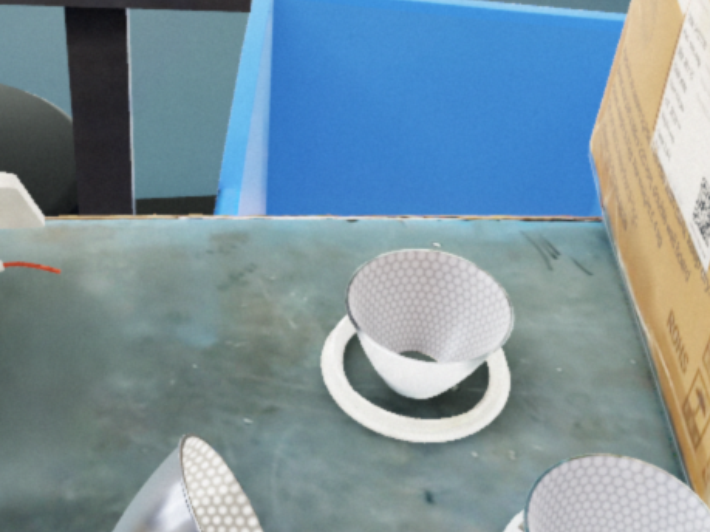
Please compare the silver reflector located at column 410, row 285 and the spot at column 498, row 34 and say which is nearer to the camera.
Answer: silver reflector located at column 410, row 285
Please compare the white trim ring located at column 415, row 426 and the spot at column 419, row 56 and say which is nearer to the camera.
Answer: white trim ring located at column 415, row 426
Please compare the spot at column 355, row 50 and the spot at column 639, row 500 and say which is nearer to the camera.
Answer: spot at column 639, row 500
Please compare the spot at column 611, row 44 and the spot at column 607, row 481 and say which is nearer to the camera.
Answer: spot at column 607, row 481
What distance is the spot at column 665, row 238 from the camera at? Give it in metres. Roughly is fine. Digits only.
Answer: 0.52
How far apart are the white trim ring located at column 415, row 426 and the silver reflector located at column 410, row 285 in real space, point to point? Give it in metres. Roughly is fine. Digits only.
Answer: 0.07
